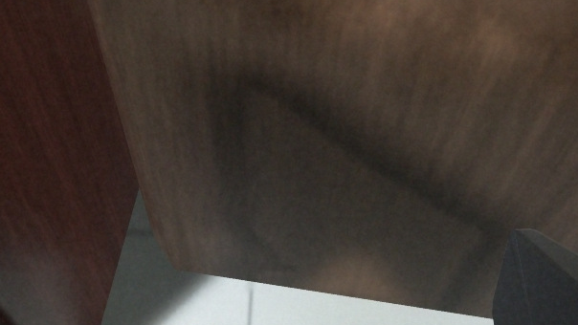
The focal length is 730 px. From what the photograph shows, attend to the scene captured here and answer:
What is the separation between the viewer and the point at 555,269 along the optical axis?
0.08 meters

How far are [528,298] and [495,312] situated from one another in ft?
0.04

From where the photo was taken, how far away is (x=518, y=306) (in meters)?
0.09

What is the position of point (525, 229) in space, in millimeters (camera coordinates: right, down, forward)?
(28, 8, 88)

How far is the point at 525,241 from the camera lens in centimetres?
8.5

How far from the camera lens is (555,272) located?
76 mm

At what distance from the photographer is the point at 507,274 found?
0.09m

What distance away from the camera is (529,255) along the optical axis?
84 millimetres

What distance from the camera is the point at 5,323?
0.54m

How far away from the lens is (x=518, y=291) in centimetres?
8.8

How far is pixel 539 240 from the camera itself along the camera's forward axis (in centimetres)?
8.5

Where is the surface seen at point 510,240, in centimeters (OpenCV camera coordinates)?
(2.7, 1.0, 9.0)

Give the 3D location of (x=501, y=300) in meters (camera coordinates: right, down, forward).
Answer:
(0.027, 0.017, 0.093)
